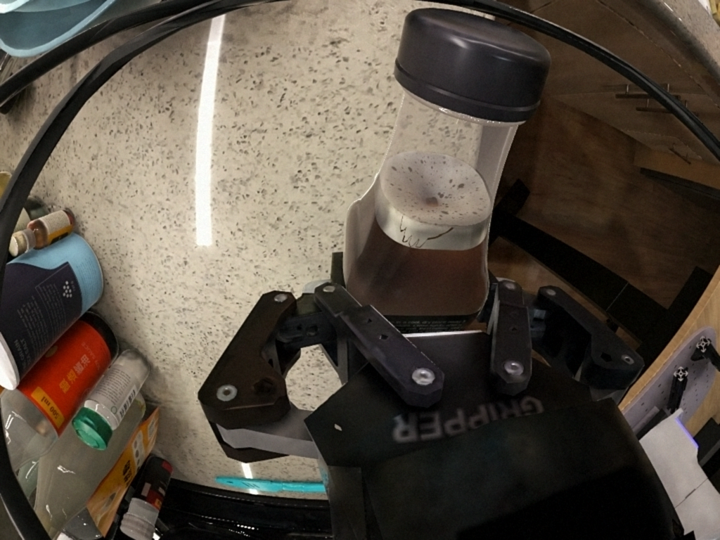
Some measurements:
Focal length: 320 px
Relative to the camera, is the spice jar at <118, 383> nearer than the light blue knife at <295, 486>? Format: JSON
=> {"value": true}
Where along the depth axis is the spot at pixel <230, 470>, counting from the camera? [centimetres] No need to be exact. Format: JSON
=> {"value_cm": 37}
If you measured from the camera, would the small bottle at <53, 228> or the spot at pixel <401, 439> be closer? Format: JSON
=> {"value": "spot at pixel <401, 439>"}
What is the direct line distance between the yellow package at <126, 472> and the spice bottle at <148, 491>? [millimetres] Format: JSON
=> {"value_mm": 113}
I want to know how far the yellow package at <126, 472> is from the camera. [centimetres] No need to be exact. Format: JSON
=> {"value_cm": 23}
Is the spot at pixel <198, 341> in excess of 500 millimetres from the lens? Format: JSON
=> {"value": false}
